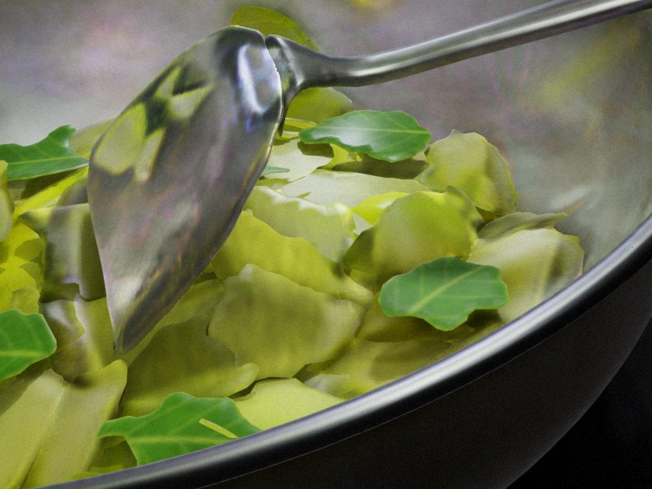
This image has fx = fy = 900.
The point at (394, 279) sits 23.9 cm from the camera.
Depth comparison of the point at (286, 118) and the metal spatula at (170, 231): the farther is the point at (286, 118).
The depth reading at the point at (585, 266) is 25.4 cm.
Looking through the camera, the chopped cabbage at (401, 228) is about 25.5 cm away.
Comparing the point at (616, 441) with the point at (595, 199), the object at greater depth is the point at (595, 199).
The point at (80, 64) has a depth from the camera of 37.8 cm.
